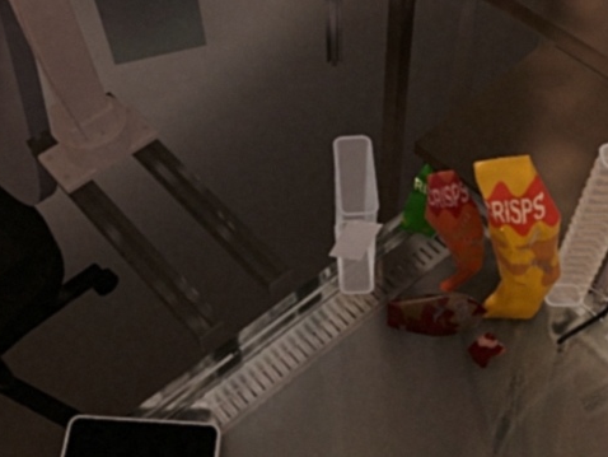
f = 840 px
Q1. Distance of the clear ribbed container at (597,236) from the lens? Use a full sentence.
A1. The camera is separated from the clear ribbed container at (597,236) by 79.0 centimeters.

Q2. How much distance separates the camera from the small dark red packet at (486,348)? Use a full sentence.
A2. The small dark red packet at (486,348) appears at a camera distance of 83.8 centimeters.

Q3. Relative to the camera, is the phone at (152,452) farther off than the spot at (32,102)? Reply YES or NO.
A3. NO

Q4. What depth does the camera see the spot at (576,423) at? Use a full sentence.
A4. The camera is separated from the spot at (576,423) by 83.0 centimeters.

